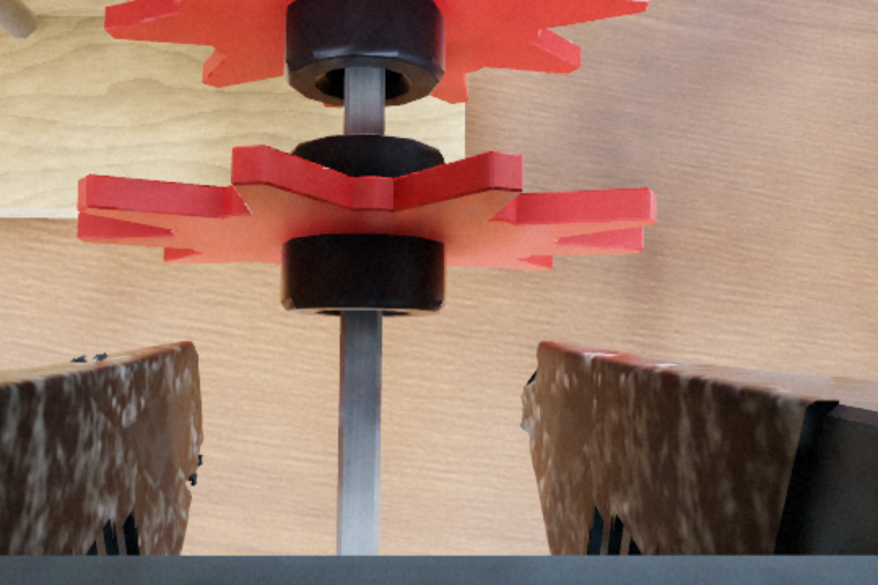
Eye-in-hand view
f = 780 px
Prompt: Within 3 cm, is the end effector aimed at the wheel @ (355, 233)? Return a boolean.
Response: true

Prompt: Is the point at (873, 244) leftward or rightward of the gripper?
Response: right

Prompt: Looking down the gripper's axis, how far ahead of the tips is the wheel @ (355, 233) (cm)?
Response: 0.9

Prompt: I'm aiming for the point at (296, 350): left or right from here?
Response: left

